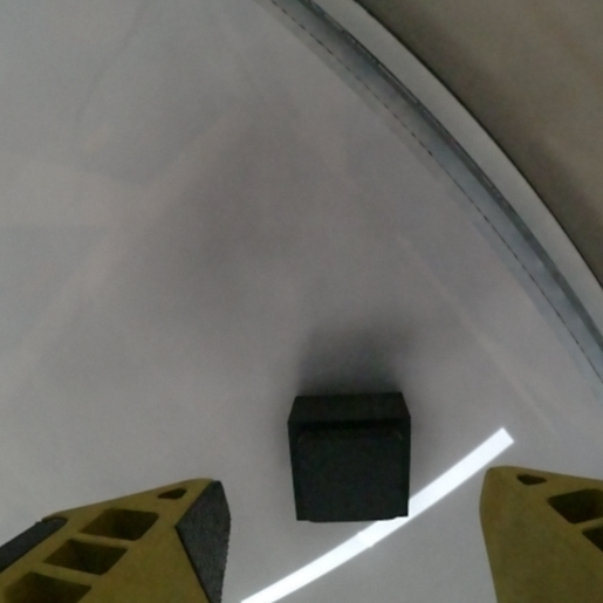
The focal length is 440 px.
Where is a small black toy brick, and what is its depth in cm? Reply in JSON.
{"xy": [355, 442], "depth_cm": 10.6}
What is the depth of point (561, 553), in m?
0.050
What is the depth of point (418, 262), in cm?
12.1
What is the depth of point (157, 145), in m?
0.119
